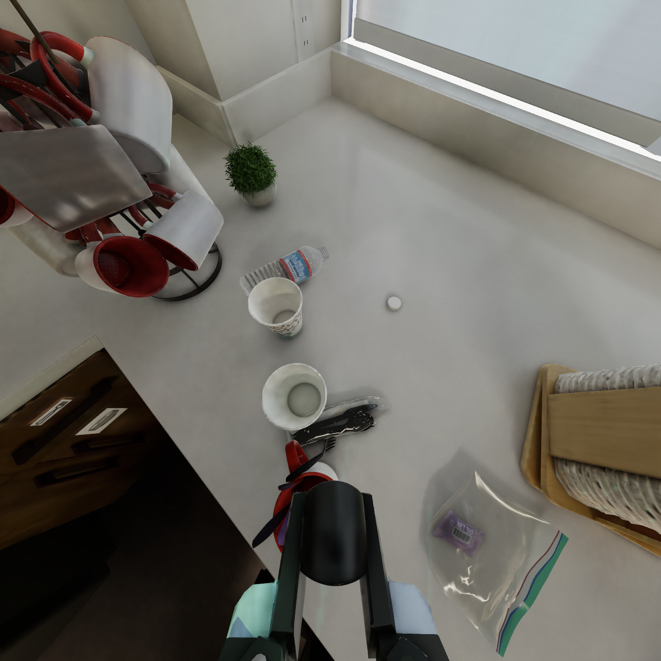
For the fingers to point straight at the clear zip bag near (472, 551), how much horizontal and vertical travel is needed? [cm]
Adjust 19.5 cm to the right and 27.5 cm down.
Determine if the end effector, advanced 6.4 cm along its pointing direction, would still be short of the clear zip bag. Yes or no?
yes
